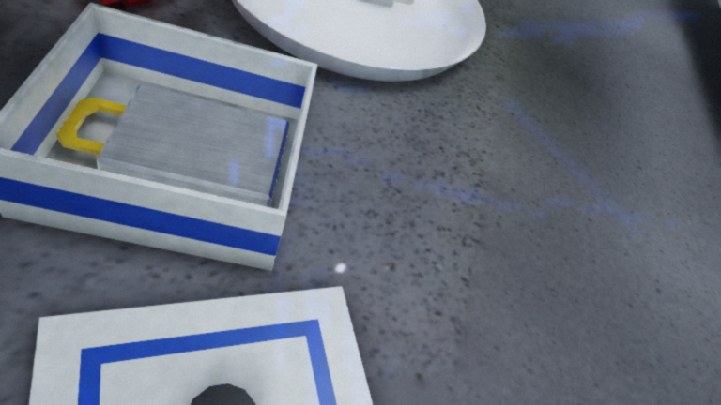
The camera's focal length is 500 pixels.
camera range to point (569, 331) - 9 in
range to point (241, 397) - 6 in
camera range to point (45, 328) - 6 in
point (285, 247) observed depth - 9 in
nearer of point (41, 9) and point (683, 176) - Point (41, 9)
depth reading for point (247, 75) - 10 in
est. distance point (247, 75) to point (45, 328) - 5 in
